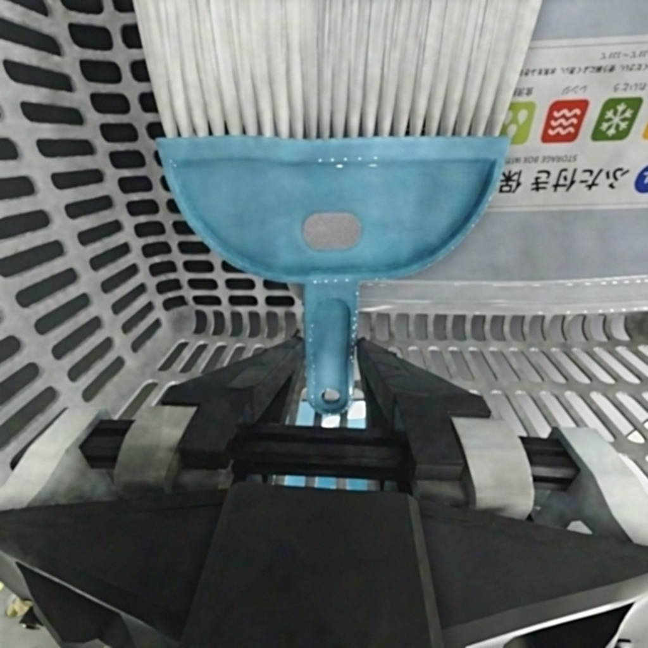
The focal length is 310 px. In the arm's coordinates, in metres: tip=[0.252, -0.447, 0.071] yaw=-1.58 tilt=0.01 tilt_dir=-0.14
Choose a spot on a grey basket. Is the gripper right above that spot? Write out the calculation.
Grey basket: pixel (18, 131)
Spot straight below the gripper: (334, 280)
Error right in the image: about -0.143 m
Error up in the image: about 0.092 m
Image right, in the arm's axes = (cos(yaw), sin(yaw)) = (cos(-1.58), sin(-1.58)) = (-0.009, -1.000)
Image up, in the arm's axes = (-sin(yaw), cos(yaw)) = (1.000, -0.009)
Move = error right * image right + error up * image up = -0.143 * (-0.009, -1.000) + 0.092 * (1.000, -0.009) = (0.093, 0.142) m
Goal = tip + move = (0.252, -0.447) + (0.093, 0.142) = (0.345, -0.305) m
Length of the move = sqrt(0.093^2 + 0.142^2) = 0.170 m
Lined up (within 0.02 m)? 0.170 >= 0.02, so no
